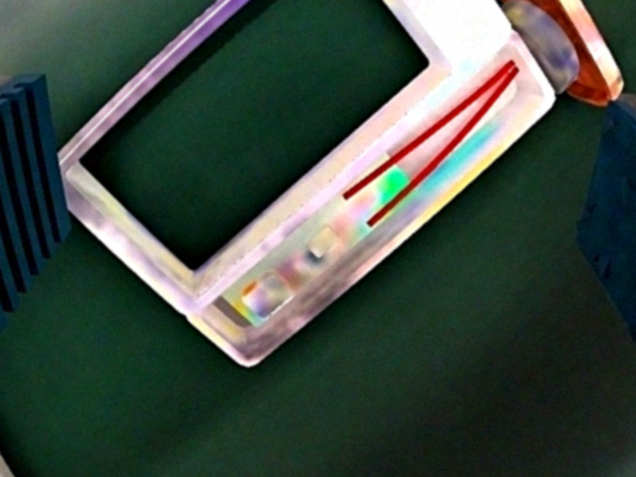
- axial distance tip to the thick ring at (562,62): 1.5 inches
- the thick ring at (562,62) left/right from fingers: 1.8 inches right
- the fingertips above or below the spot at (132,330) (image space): above
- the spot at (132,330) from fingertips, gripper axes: 1.7 inches left, then 2.1 inches down, then 1.0 inches forward
